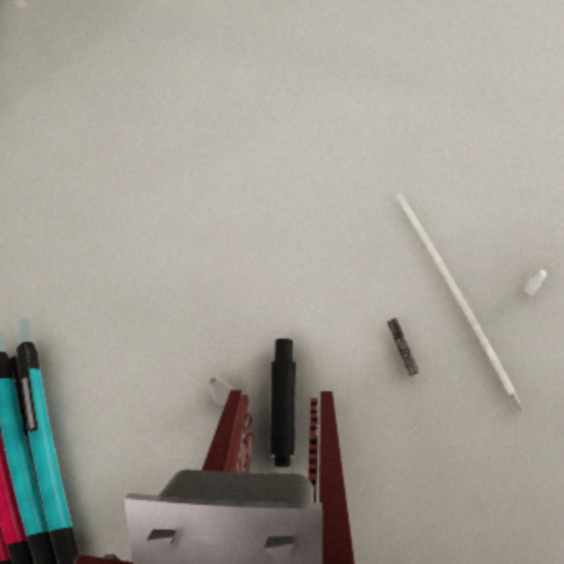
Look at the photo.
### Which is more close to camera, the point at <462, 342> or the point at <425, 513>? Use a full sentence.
Between the point at <462, 342> and the point at <425, 513>, the lens is nearest to the point at <425, 513>.

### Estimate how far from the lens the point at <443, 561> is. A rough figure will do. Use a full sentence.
Along the camera's viewing axis, the point at <443, 561> is 6 in out.

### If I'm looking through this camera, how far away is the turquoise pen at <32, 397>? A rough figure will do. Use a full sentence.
The z-distance from the camera to the turquoise pen at <32, 397> is 7 in.

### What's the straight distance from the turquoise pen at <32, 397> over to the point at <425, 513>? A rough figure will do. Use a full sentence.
The point at <425, 513> lies at a distance from the turquoise pen at <32, 397> of about 6 in.

